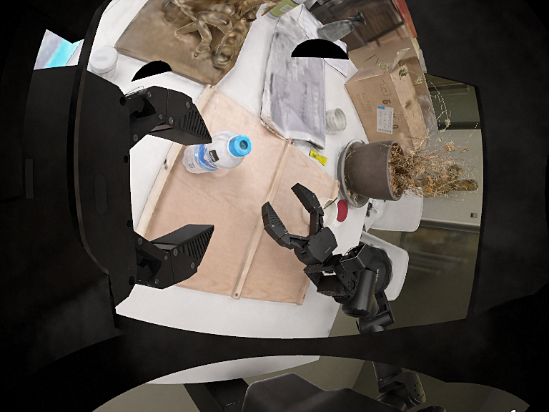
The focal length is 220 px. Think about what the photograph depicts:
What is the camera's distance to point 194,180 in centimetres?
46.6

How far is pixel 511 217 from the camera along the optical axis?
0.031 feet

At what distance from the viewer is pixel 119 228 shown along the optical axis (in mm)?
67

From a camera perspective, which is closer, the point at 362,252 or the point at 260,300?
the point at 362,252

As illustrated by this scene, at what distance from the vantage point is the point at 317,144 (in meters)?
0.67

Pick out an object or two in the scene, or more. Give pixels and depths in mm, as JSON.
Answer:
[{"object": "white drink bottle", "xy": [198, 154], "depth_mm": 365}, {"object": "dark grey pot", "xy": [365, 166], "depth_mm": 721}, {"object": "grey pot saucer", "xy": [354, 144], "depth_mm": 829}, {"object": "grey printed paper sheets", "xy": [284, 104], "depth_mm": 608}]

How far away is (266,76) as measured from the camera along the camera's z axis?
0.55 m

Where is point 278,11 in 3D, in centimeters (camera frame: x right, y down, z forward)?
(1.2, -60.4, 51.1)

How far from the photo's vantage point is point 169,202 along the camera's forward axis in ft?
1.42

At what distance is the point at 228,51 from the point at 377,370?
0.94 metres

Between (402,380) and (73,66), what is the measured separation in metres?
0.74

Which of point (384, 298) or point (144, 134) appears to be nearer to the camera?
point (144, 134)

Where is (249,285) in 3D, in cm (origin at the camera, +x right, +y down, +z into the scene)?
(-6.8, 21.9, 58.5)

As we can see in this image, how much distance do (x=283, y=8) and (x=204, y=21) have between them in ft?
1.09

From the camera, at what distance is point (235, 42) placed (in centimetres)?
41.6

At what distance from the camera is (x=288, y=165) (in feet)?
2.10

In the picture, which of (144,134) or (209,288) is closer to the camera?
(144,134)

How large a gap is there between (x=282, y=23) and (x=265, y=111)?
14.02 inches
